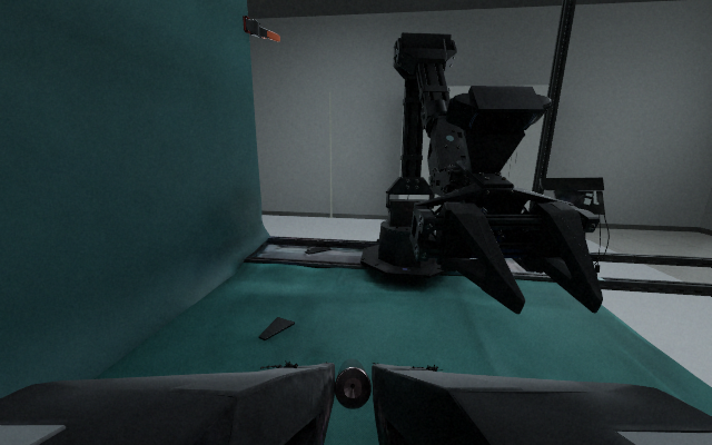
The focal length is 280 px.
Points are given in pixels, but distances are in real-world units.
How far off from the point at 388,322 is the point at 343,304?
3.62 inches

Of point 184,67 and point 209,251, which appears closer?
point 184,67

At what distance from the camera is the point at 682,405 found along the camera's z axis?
0.030 m

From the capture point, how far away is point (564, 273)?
0.217m

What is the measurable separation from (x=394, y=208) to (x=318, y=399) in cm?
54.8

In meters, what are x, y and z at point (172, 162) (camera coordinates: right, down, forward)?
(-0.308, -0.100, 0.476)

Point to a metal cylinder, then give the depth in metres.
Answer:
(352, 393), 0.092 metres

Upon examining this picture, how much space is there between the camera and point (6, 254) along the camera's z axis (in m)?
0.274

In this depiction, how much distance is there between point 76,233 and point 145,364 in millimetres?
180

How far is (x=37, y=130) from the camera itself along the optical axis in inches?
11.59

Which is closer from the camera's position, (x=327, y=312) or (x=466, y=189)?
(x=466, y=189)

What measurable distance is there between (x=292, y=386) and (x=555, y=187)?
0.669 meters

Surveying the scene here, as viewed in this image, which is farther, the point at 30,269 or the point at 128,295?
the point at 128,295

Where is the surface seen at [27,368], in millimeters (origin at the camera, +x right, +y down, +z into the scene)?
(-332, 148, 286)

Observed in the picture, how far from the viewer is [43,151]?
301 mm

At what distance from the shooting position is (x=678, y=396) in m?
0.318

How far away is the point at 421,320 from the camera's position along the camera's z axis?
1.494ft

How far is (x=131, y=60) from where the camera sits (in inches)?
15.57
